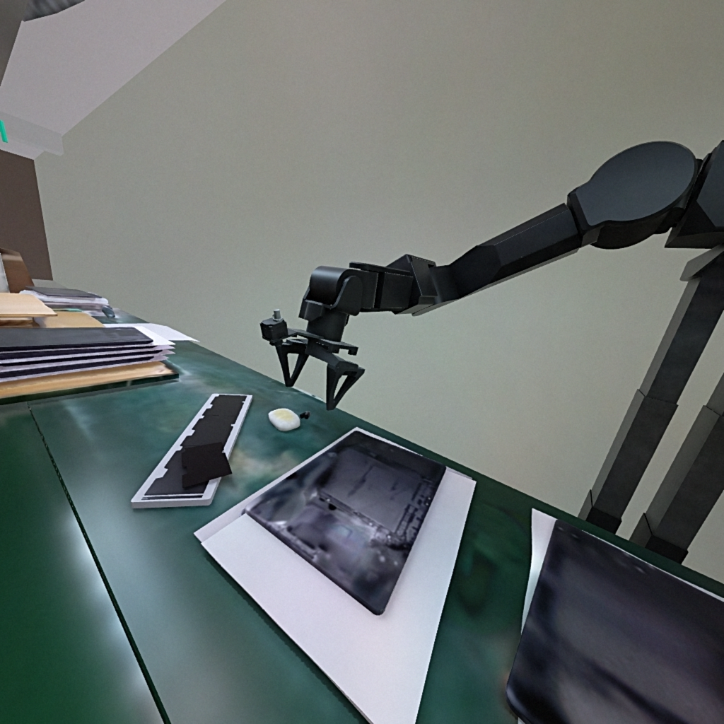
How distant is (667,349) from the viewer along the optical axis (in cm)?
49.0

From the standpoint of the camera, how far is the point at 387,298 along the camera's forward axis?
1.541ft

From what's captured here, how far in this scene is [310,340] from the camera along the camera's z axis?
1.259ft

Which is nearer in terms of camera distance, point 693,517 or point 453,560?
point 453,560

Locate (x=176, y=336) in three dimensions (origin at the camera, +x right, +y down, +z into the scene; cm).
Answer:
(-66.8, -9.3, 94.8)

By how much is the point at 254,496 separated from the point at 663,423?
28.45 inches

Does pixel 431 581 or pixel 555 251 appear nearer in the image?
pixel 431 581

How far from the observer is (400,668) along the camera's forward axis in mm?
176

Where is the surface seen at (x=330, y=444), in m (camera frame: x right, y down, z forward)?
(-0.051, 0.134, 0.430)

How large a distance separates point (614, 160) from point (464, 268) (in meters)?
0.262

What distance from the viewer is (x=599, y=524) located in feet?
1.887

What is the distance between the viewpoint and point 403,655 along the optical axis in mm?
183

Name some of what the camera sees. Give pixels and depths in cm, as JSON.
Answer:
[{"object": "stacked panels", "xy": [9, 368], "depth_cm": 44.6}, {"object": "black panel", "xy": [319, 517], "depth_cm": 27.5}, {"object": "long narrow strip", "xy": [167, 485], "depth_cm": 29.6}]

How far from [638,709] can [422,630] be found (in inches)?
5.59

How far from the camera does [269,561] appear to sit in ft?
0.762

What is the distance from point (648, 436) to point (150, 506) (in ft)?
2.675

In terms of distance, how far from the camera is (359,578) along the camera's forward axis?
223 mm

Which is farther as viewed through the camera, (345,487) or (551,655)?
(345,487)
